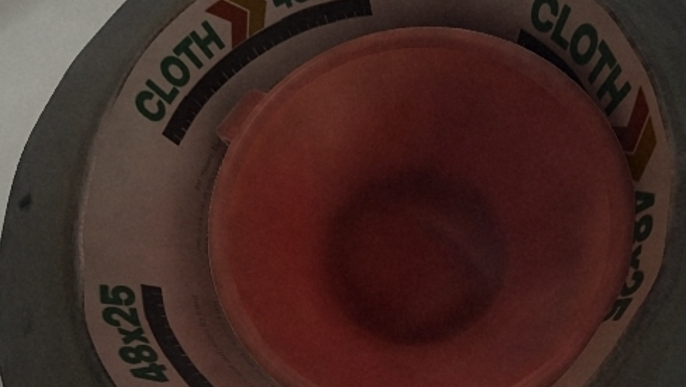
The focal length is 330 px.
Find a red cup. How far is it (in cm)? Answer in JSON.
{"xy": [456, 266], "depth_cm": 8.1}
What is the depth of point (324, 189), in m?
0.078
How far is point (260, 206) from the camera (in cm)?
6.1
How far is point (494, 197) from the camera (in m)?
0.075
